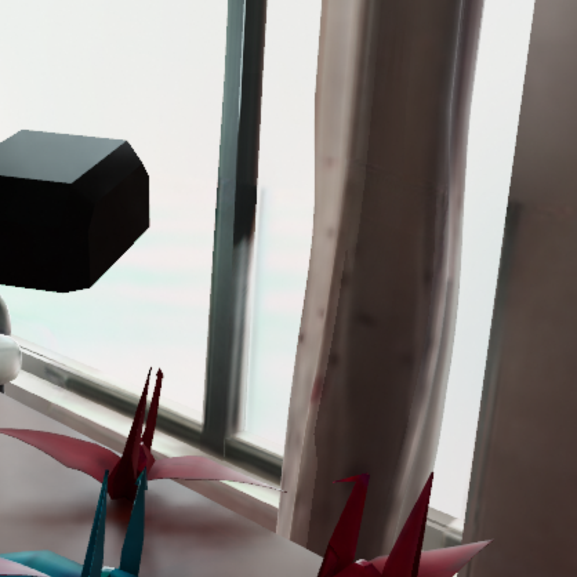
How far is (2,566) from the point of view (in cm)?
35.9

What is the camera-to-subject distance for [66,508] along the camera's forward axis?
466mm

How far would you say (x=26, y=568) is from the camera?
361 millimetres

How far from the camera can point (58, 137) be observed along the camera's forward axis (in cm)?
32.7
